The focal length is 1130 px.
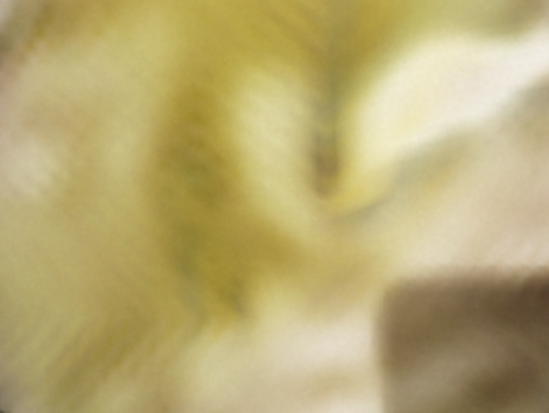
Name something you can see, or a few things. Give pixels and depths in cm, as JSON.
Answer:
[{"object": "yellowish leaf scrap", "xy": [146, 349], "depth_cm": 6.4}]

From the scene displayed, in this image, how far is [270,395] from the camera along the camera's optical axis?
0.064 meters

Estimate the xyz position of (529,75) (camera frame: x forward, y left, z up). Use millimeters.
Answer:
(55, -12, 6)

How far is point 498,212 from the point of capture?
0.058 meters

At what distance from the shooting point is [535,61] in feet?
0.179

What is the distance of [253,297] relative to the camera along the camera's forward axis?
0.061 metres

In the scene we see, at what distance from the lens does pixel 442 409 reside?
0.064 metres

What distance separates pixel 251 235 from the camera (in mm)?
60

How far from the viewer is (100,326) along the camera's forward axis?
0.063m

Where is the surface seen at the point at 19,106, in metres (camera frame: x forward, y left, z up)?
(0.059, 0.013, 0.005)

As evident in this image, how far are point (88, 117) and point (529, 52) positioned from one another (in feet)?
0.073

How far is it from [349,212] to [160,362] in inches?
0.57

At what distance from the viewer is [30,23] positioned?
5.7cm
